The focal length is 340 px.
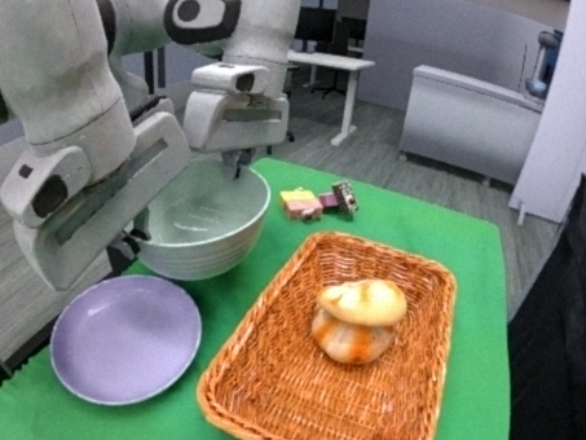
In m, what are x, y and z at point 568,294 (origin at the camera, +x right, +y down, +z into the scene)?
(0.808, 0.211, 0.767)

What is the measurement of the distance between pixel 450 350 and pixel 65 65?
506mm

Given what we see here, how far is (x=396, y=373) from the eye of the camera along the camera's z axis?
13.96 inches

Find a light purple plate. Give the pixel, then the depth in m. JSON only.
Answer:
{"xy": [140, 339], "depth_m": 0.384}

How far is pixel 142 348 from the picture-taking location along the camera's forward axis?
373 millimetres

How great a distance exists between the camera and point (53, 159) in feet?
0.673

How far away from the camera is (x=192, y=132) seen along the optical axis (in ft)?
1.252

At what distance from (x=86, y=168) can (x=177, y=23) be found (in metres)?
0.253

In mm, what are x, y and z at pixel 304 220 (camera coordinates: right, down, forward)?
(22, 1, 645)

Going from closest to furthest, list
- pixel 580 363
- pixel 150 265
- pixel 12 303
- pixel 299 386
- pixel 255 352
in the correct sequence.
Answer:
pixel 255 352 → pixel 299 386 → pixel 150 265 → pixel 580 363 → pixel 12 303

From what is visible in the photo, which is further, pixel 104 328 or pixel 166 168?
pixel 104 328

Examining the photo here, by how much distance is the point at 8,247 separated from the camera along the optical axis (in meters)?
1.522

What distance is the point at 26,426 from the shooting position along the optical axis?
0.847ft

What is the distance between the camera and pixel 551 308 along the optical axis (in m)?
0.842

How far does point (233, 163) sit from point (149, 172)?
16.0 centimetres

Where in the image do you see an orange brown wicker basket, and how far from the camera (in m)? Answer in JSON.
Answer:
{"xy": [340, 439], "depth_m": 0.293}

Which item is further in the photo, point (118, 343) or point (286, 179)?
point (286, 179)

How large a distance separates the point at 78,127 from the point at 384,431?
370mm

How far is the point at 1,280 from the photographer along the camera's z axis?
4.312 ft
